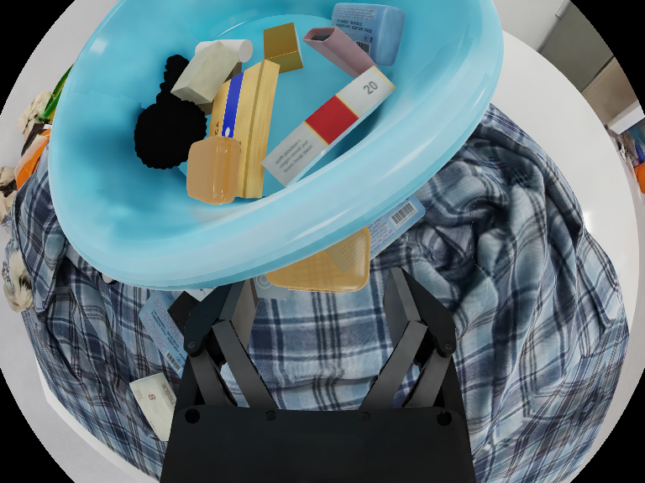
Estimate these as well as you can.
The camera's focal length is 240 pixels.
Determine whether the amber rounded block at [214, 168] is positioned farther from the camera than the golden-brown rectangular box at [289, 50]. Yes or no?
No.

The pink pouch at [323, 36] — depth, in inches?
4.7 inches.

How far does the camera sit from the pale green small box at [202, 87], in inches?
5.4 inches.

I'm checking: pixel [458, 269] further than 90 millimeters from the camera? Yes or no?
Yes.

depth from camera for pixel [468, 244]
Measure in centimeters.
15.3 centimeters.

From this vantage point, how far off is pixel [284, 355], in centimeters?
16.7 centimeters.

